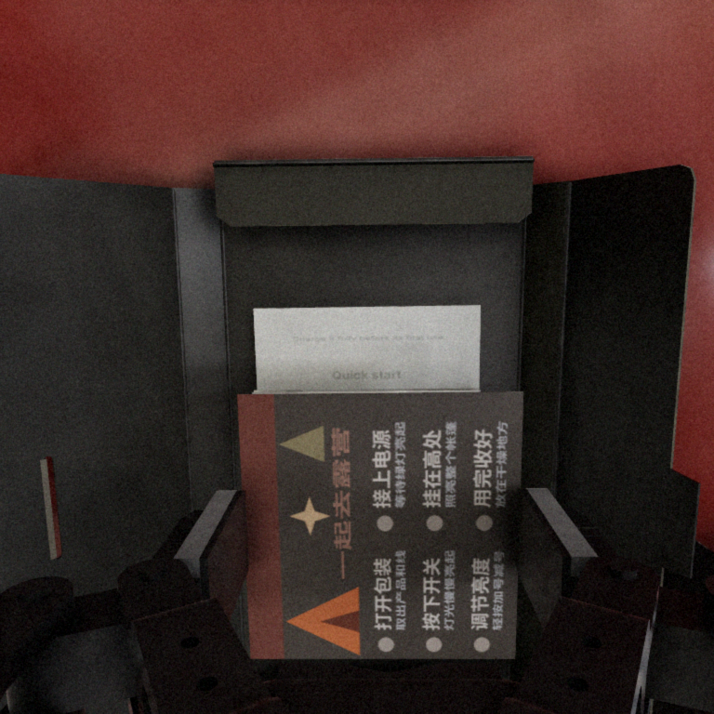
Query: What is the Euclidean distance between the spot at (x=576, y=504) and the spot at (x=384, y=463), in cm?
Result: ~6.9 centimetres
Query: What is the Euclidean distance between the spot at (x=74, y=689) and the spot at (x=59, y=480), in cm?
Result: ~7.3 centimetres
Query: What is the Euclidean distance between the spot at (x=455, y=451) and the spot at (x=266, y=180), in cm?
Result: ~9.2 centimetres
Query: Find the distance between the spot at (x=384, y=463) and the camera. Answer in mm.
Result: Approximately 148 millimetres.
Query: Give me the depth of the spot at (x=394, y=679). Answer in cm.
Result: Maybe 8.2 centimetres.
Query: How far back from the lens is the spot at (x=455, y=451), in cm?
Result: That's 14.7 centimetres.
